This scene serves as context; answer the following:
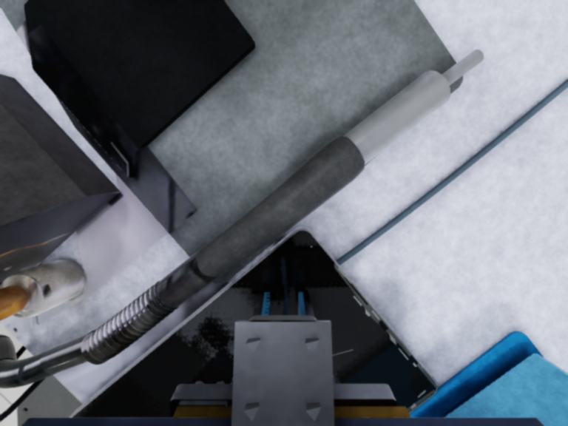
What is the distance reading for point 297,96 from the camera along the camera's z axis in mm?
167

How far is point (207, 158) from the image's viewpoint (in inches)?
6.70

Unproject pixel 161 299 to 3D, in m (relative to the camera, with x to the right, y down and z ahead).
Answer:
(-0.076, 0.053, 0.158)

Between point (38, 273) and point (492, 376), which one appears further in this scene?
point (492, 376)

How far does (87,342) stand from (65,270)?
5.3 cm

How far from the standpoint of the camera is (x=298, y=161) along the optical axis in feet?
0.561

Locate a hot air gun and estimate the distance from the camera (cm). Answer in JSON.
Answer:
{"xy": [165, 297], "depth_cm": 15.8}

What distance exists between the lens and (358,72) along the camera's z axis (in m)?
0.166

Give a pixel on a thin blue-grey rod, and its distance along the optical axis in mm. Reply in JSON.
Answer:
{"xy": [371, 239], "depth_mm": 188}

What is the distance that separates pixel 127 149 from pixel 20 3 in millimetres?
111

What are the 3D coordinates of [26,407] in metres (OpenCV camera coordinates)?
(-0.630, 0.476, 0.628)

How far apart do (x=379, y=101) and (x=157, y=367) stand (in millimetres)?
247

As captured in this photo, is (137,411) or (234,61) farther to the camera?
(137,411)

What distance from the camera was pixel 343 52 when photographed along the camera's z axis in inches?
6.49

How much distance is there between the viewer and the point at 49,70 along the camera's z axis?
0.523 ft

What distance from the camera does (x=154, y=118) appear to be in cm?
16.3

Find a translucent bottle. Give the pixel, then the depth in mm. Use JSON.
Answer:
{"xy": [49, 279], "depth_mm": 166}

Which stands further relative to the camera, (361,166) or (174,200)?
(174,200)

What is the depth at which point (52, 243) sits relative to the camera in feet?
0.590

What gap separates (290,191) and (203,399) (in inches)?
4.04
